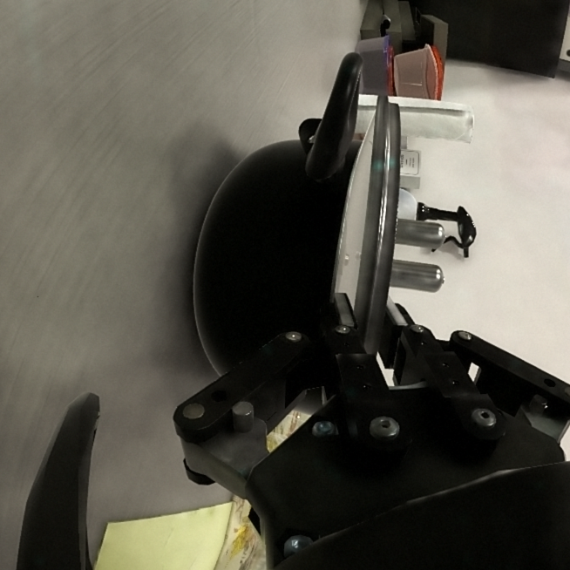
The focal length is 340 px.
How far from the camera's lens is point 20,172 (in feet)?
0.336

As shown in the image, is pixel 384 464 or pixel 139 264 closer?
pixel 384 464

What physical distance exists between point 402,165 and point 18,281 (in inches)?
33.14

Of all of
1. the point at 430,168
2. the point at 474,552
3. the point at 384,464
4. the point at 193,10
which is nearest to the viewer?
the point at 474,552

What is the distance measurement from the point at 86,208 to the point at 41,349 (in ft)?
0.230

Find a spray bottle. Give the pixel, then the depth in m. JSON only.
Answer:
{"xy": [464, 223], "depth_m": 0.668}

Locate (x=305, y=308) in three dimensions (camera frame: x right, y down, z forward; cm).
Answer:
(1.1, 1.3, 18.5)

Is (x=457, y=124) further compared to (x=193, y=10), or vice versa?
(x=457, y=124)

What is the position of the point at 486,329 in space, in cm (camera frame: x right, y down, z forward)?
(42.6, 9.6, 62.5)

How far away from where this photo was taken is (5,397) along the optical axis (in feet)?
0.348

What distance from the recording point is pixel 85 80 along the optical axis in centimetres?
11.9

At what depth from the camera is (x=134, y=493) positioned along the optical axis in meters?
0.192

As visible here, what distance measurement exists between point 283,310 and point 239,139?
0.527ft

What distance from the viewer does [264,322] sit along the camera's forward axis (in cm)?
19.6

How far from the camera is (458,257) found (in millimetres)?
712

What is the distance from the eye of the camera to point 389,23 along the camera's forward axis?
608mm

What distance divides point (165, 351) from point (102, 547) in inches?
5.94

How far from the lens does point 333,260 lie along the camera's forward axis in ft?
0.587
